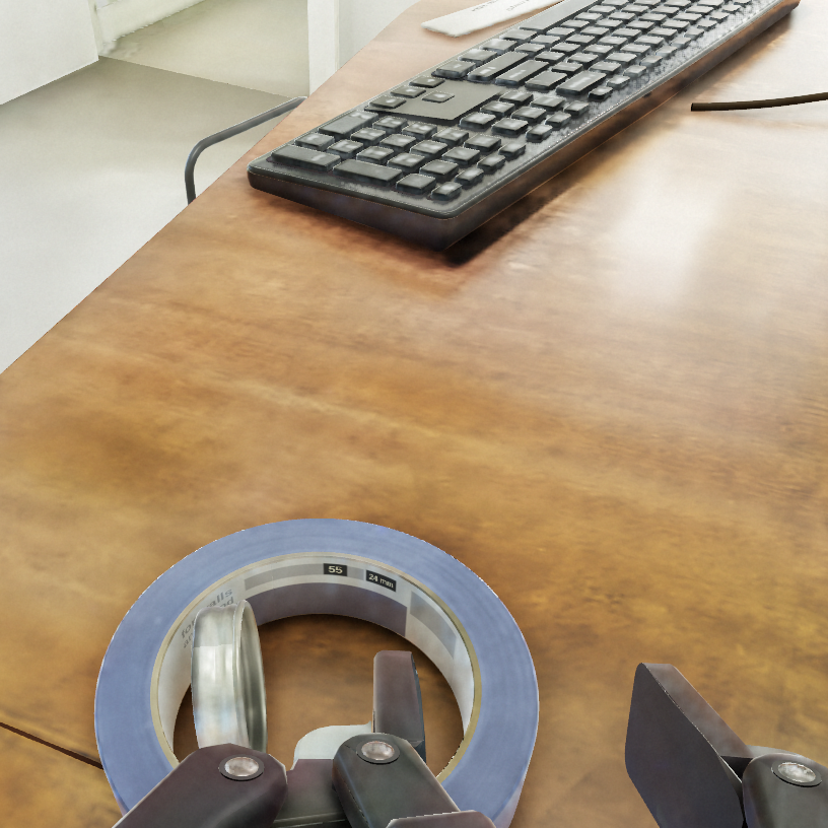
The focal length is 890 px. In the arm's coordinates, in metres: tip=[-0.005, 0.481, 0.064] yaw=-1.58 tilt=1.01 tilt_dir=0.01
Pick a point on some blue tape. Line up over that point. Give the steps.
Blue tape: at (145, 710)
Going straight down, the gripper lands at: (492, 798)
Gap right in the picture ≈ -0.081 m
Gap up in the picture ≈ 0.018 m
Picture right, in the arm's axes = (cos(yaw), sin(yaw)) = (cos(-1.58), sin(-1.58)) = (-0.009, -1.000)
Picture up, in the arm's axes = (-sin(yaw), cos(yaw)) = (1.000, -0.009)
Move = gap right * picture right + gap up * picture up = -0.081 * (-0.009, -1.000) + 0.018 * (1.000, -0.009) = (0.019, 0.081) m
Target = tip + move = (-0.005, 0.481) + (0.019, 0.081) = (0.014, 0.562) m
Length of the move = sqrt(0.019^2 + 0.081^2) = 0.083 m
Lined up before the move (within 0.02 m)? 0.083 >= 0.02, so no
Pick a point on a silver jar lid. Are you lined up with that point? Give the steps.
Silver jar lid: at (236, 701)
Going straight down, the gripper lands at: (492, 798)
Gap right in the picture ≈ -0.057 m
Gap up in the picture ≈ 0.014 m
Picture right, in the arm's axes = (cos(yaw), sin(yaw)) = (cos(-1.58), sin(-1.58)) = (-0.009, -1.000)
Picture up, in the arm's axes = (-sin(yaw), cos(yaw)) = (1.000, -0.009)
Move = gap right * picture right + gap up * picture up = -0.057 * (-0.009, -1.000) + 0.014 * (1.000, -0.009) = (0.015, 0.057) m
Target = tip + move = (-0.005, 0.481) + (0.015, 0.057) = (0.010, 0.538) m
Length of the move = sqrt(0.015^2 + 0.057^2) = 0.059 m
Lined up (within 0.02 m)? 0.059 >= 0.02, so no
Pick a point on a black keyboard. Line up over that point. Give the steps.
Black keyboard: at (424, 181)
Going straight down, the gripper lands at: (492, 798)
Gap right in the picture ≈ -0.005 m
Gap up in the picture ≈ 0.310 m
Picture right, in the arm's axes = (cos(yaw), sin(yaw)) = (cos(-1.58), sin(-1.58)) = (-0.009, -1.000)
Picture up, in the arm's axes = (-sin(yaw), cos(yaw)) = (1.000, -0.009)
Move = gap right * picture right + gap up * picture up = -0.005 * (-0.009, -1.000) + 0.310 * (1.000, -0.009) = (0.310, 0.002) m
Target = tip + move = (-0.005, 0.481) + (0.310, 0.002) = (0.305, 0.483) m
Length of the move = sqrt(0.310^2 + 0.002^2) = 0.310 m
Lined up before the move (within 0.02 m)? 0.310 >= 0.02, so no
